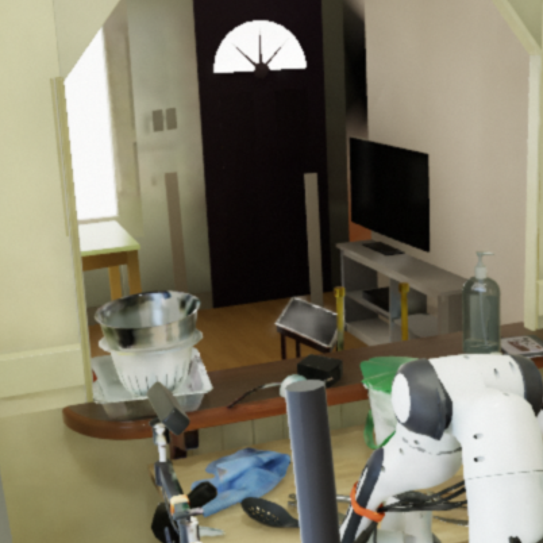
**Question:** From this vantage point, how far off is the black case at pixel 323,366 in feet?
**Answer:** 8.2 ft

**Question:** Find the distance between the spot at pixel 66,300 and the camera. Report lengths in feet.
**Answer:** 7.9 ft

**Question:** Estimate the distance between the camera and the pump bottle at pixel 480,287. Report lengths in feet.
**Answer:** 8.5 ft

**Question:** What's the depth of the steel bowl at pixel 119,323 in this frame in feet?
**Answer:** 8.2 ft

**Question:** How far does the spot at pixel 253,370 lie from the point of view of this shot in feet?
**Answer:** 8.6 ft

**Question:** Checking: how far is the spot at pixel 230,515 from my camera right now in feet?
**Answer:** 7.2 ft

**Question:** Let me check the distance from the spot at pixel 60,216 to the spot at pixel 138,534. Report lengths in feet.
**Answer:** 2.7 ft

